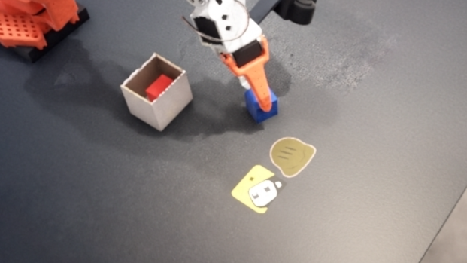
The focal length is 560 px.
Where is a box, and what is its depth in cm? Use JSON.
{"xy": [171, 105], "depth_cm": 65.6}
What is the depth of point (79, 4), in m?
0.746
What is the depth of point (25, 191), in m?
0.622
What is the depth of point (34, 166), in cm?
63.8
